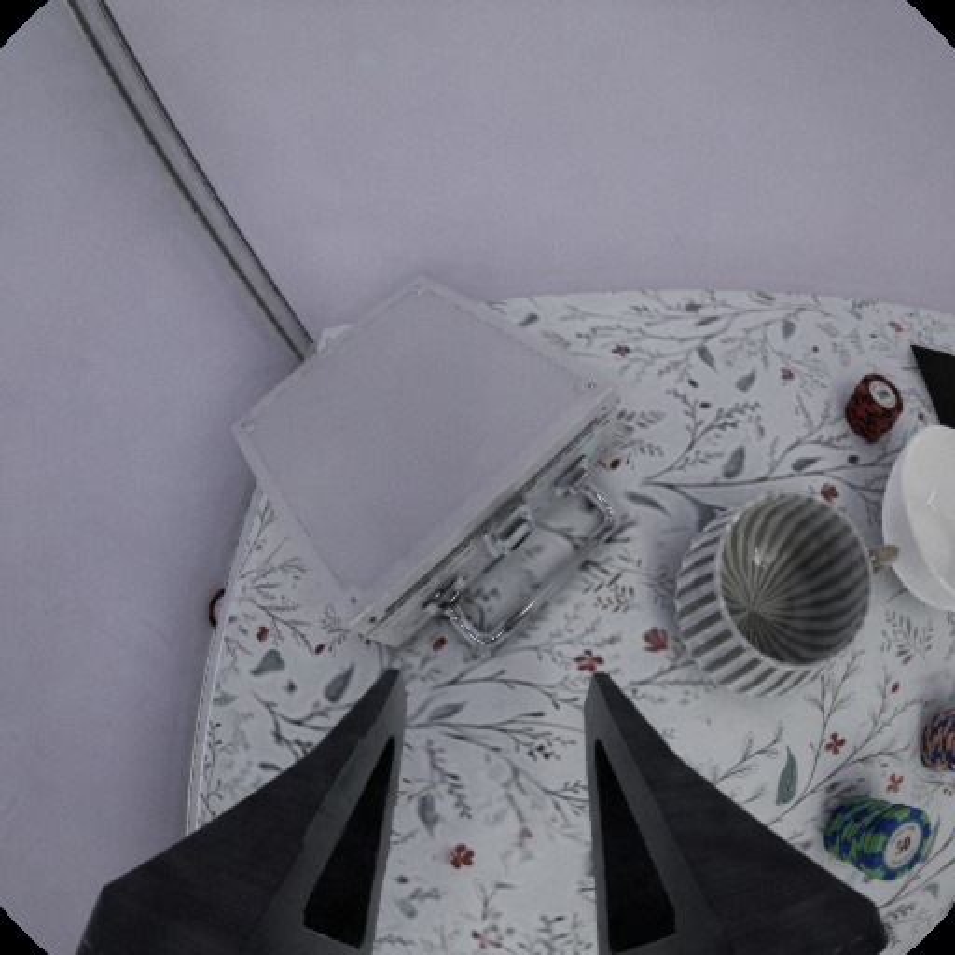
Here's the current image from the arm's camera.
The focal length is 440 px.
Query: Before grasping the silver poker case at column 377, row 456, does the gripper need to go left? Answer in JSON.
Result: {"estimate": true}
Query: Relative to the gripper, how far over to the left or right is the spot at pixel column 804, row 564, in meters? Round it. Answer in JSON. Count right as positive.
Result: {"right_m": 0.18}
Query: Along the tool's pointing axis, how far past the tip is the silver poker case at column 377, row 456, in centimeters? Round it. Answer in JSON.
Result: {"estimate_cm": 17}
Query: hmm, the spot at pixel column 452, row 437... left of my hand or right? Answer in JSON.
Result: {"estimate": "left"}
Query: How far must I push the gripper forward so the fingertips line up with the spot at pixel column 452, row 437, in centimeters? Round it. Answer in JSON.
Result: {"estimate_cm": 17}
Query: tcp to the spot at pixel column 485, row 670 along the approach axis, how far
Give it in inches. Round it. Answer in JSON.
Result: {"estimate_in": 4}
